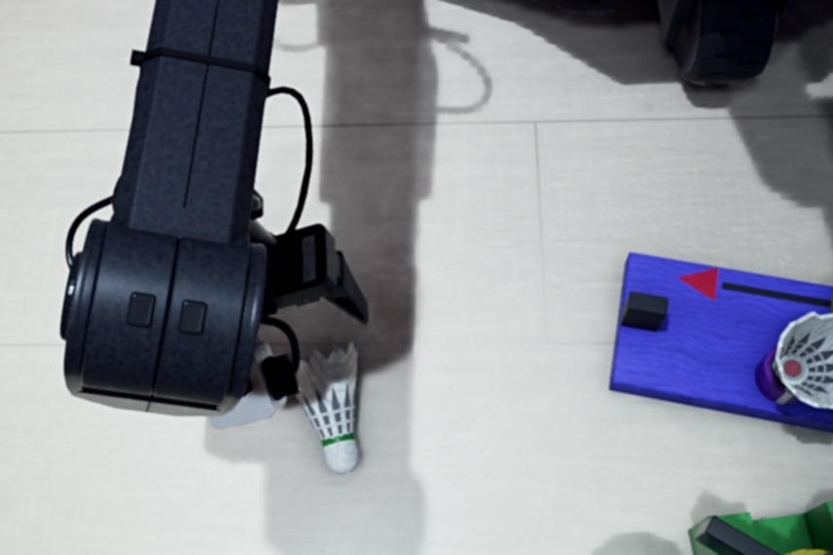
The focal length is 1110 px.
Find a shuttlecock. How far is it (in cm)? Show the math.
Pixel: (320, 391)
Endpoints: (326, 356), (327, 465)
Apparent span = sqrt((327 - 326)^2 + (465 - 356)^2) = 109 px
Actual span ≈ 8.3 cm
Distance = focal length * actual span / apparent span = 1110 * 8.3 / 109 = 84.5 cm
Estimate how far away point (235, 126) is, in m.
0.43
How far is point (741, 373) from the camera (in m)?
0.82
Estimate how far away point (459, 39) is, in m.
0.99
